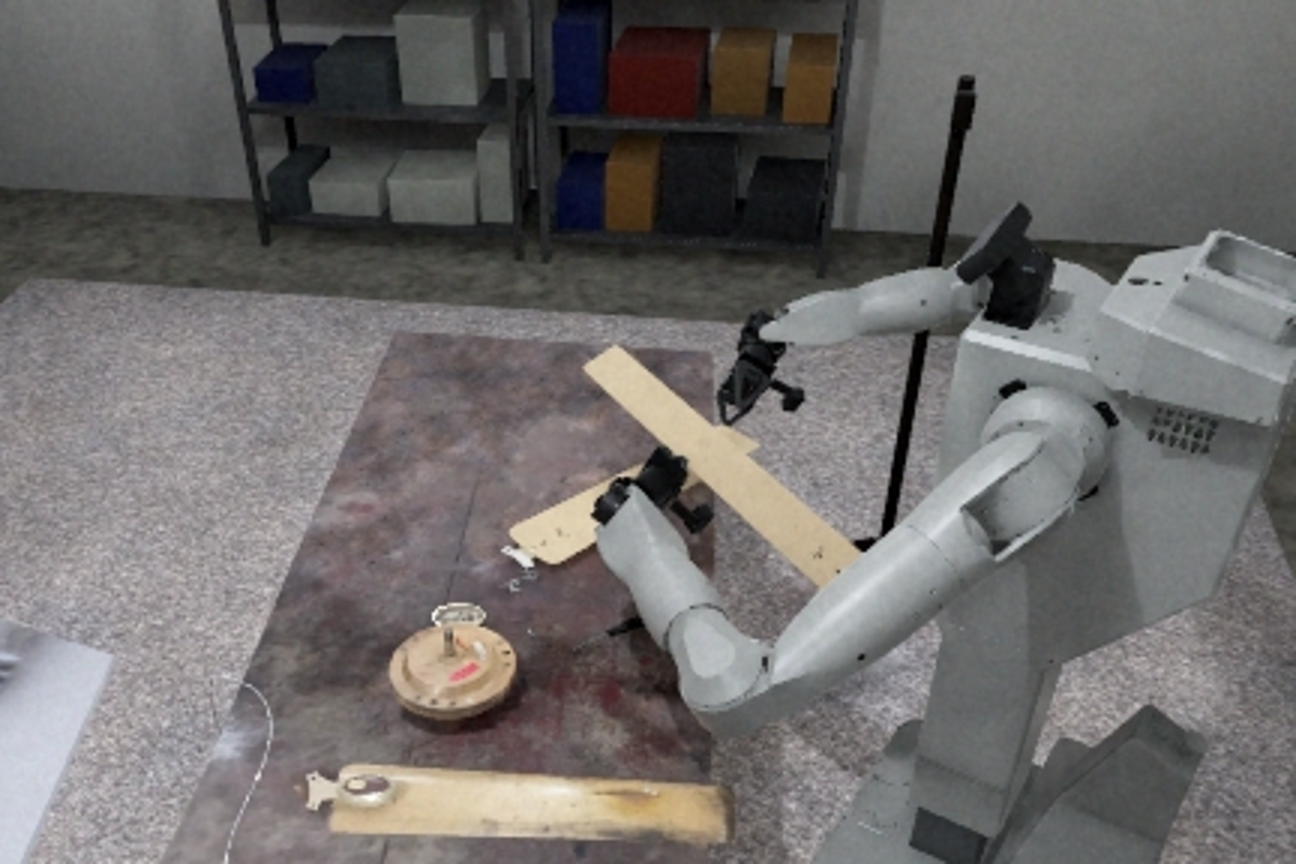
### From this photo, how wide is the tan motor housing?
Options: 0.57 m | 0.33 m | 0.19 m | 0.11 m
0.19 m

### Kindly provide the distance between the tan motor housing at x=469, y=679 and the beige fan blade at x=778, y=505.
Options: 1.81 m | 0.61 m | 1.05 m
0.61 m

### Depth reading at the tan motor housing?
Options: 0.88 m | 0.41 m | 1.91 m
1.91 m

